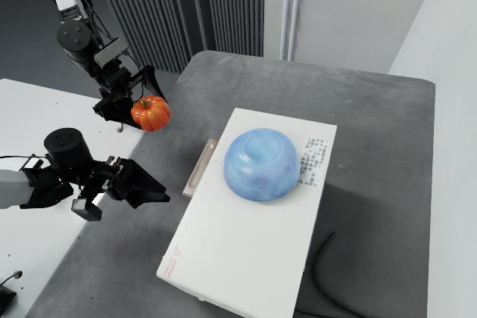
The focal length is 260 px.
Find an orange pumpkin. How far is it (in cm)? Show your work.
Location: (144, 112)
Edge pixels: (140, 99), (162, 127)
Apparent size = sqrt((162 - 140)^2 + (127 - 99)^2) = 36 px
Physical size ≈ 7.3 cm
Depth = focal length * physical size / apparent size = 260 * 7.3 / 36 = 52.7 cm
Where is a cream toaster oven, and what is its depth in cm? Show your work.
Location: (216, 231)
Edge pixels: (187, 198), (314, 230)
Apparent size = sqrt((314 - 187)^2 + (230 - 198)^2) = 131 px
Physical size ≈ 21.8 cm
Depth = focal length * physical size / apparent size = 260 * 21.8 / 131 = 43.3 cm
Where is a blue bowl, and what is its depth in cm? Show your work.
Location: (265, 173)
Edge pixels: (222, 165), (300, 165)
Apparent size = 300 - 222 = 78 px
Physical size ≈ 12.5 cm
Depth = focal length * physical size / apparent size = 260 * 12.5 / 78 = 41.7 cm
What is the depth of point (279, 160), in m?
0.39
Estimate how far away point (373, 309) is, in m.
0.50
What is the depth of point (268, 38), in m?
1.57
